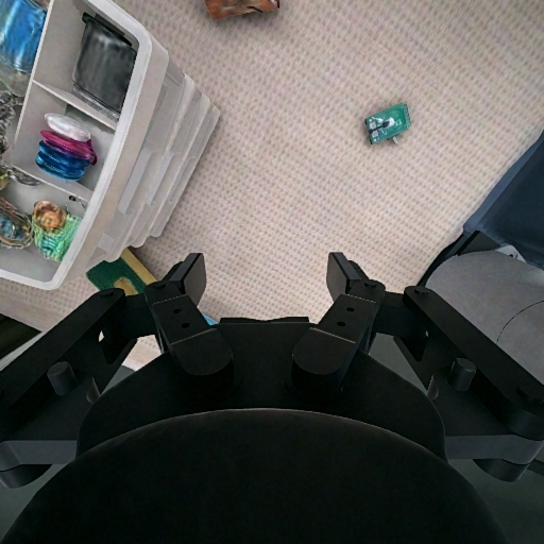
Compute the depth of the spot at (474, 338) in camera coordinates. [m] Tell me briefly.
Looks like 0.080 metres.

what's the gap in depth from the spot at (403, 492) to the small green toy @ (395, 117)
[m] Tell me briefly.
Just about 0.311 metres.

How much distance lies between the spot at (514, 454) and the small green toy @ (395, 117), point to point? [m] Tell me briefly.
I get 0.378 metres.

